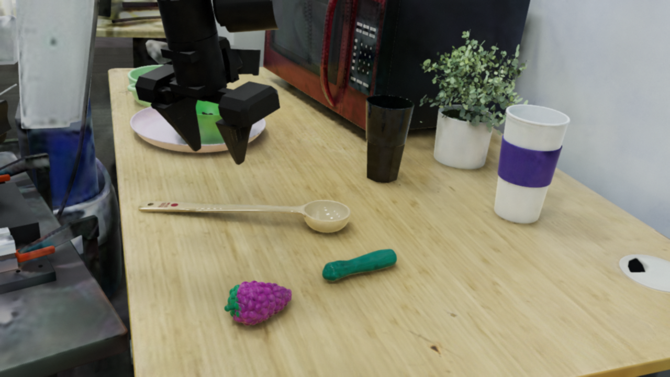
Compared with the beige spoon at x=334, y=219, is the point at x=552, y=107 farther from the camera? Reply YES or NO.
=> YES
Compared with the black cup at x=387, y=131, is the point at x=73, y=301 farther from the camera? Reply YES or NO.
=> NO
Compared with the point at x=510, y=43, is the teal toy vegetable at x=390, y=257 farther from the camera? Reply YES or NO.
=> NO
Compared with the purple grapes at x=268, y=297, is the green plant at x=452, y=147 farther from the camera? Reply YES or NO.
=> YES
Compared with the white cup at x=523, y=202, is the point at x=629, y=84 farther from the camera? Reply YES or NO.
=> YES
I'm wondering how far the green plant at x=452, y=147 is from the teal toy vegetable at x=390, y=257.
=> approx 37.5 centimeters
